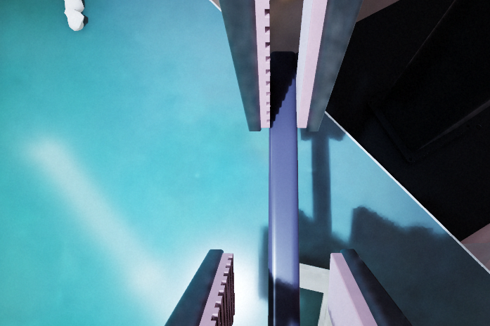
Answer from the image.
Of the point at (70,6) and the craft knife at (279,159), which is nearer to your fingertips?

craft knife at (279,159)

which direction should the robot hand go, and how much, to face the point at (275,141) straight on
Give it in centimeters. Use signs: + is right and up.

(-0.1, 3.9)

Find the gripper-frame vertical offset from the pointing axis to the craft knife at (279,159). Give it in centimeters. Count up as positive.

3.3

